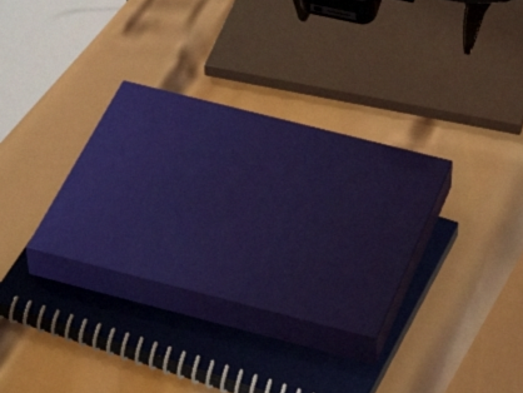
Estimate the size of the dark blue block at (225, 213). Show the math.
Real span ≈ 20.4 cm
Endpoints: (70, 172), (418, 264)
Apparent span = √((418 − 70)² + (264 − 172)²) = 360 px
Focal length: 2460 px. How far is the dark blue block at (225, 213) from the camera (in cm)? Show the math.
Depth = focal length × real span ÷ apparent span = 2460 × 20.4 ÷ 360 = 139.4 cm
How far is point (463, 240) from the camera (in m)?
1.398
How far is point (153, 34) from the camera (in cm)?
151.1
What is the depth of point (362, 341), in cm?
130.3
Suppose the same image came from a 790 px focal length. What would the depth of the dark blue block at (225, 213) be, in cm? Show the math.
Depth = focal length × real span ÷ apparent span = 790 × 20.4 ÷ 360 = 44.8 cm
